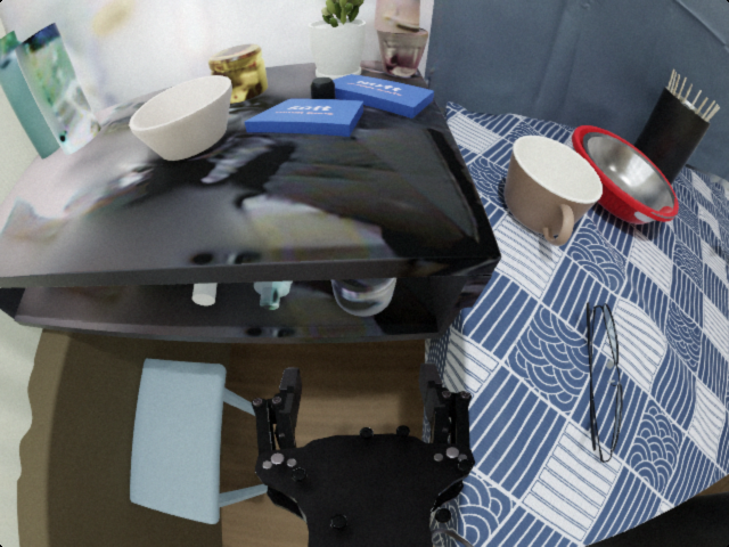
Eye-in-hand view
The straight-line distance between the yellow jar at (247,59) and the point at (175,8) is 19.8 cm.
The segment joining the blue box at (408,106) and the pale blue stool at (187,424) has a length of 58.2 cm.
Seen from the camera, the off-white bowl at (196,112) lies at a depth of 21.0 cm.
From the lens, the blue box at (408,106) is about 27.1 cm away.
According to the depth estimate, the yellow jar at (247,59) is 27.4 cm from the camera.
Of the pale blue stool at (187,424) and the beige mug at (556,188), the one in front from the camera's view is the beige mug.
